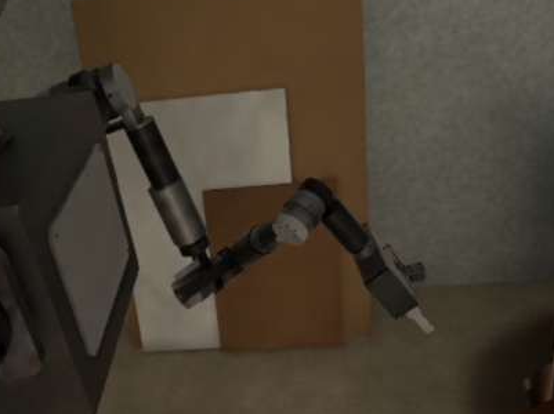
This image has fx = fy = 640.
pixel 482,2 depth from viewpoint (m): 2.00
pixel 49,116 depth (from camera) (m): 0.75
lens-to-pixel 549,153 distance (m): 2.25
